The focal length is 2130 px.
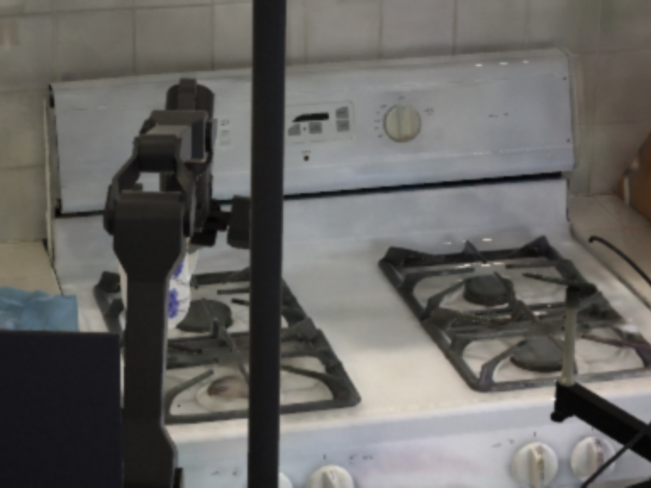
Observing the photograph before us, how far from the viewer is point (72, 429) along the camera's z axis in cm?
182.5

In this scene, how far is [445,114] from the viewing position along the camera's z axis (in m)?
2.991

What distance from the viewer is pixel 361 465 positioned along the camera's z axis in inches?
99.39

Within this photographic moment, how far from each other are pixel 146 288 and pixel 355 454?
19.88 inches

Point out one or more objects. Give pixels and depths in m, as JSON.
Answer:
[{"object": "stove grate", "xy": [333, 378], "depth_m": 2.564}]

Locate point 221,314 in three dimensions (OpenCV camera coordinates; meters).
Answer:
(-0.139, 0.094, 2.839)

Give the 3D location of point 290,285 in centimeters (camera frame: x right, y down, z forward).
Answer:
(-4.8, 5.7, 293.2)

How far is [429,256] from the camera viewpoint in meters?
2.962

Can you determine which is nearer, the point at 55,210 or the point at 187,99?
the point at 187,99

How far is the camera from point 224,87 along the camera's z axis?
114.64 inches

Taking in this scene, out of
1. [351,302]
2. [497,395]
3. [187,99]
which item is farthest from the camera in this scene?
[351,302]

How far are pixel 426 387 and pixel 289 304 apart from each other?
12.14 inches

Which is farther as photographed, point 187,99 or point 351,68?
point 351,68

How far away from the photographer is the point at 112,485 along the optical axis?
1.833 m

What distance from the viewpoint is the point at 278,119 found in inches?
70.61

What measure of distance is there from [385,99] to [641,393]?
2.019 ft

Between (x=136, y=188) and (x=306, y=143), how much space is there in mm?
485

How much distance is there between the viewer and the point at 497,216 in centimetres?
308.7
